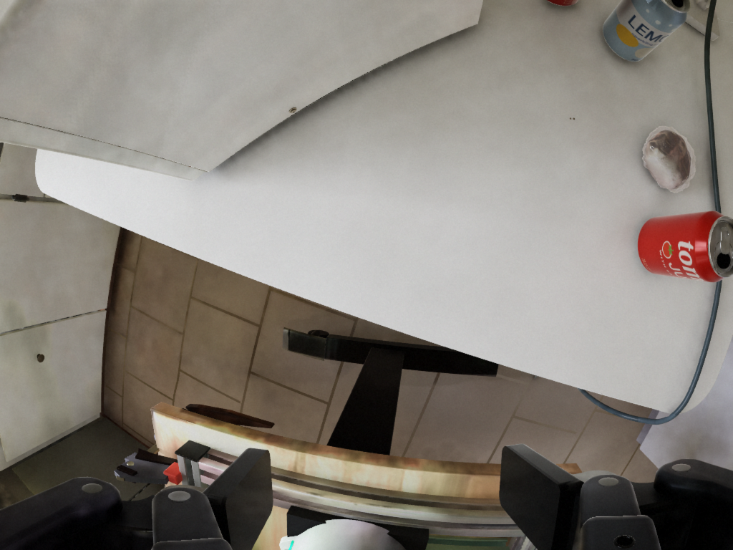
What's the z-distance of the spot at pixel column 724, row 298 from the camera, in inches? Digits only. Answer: 12
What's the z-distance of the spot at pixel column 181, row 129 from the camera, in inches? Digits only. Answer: 10
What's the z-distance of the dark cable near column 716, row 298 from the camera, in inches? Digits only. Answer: 11
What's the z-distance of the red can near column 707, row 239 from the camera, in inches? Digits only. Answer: 8
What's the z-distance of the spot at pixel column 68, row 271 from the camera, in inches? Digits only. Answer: 38
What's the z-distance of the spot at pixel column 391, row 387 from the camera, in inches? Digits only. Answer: 27
